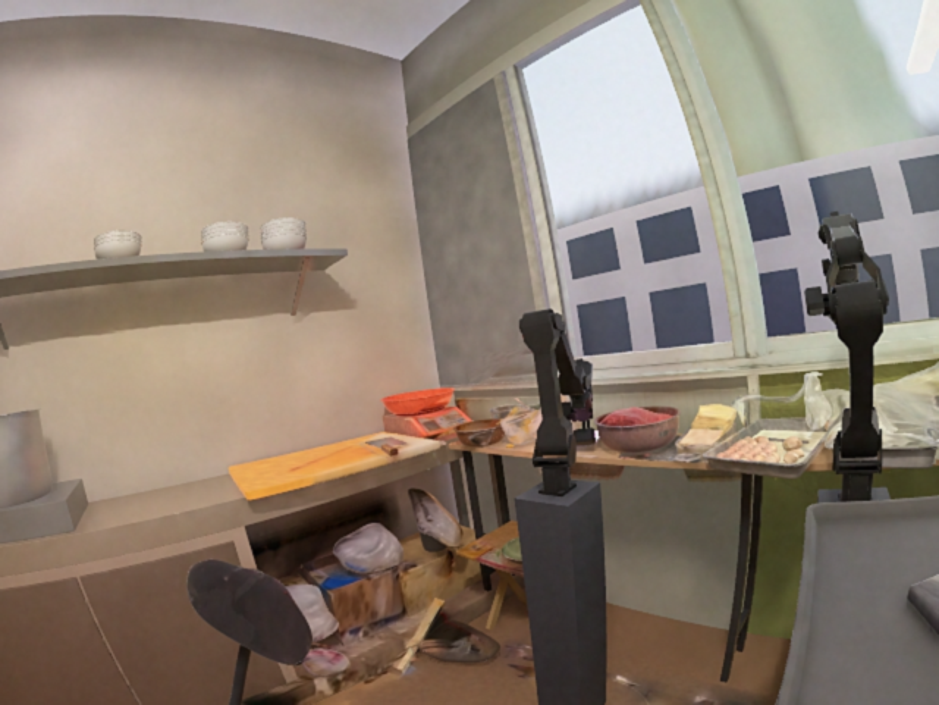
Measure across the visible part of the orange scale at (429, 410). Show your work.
True size ≈ 31.7 cm
Opposite edges: (383, 420), (460, 409)
Apparent size = √((460 − 383)² + (420 − 409)²) = 78 px
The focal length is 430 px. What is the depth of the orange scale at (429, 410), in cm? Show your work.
Depth = focal length × true size ÷ apparent size = 430 × 31.7 ÷ 78 = 174.8 cm
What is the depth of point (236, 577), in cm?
52.6
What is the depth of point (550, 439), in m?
0.908
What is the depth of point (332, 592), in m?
1.252
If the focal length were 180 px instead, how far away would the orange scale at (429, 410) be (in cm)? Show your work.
Depth = focal length × true size ÷ apparent size = 180 × 31.7 ÷ 78 = 73.2 cm
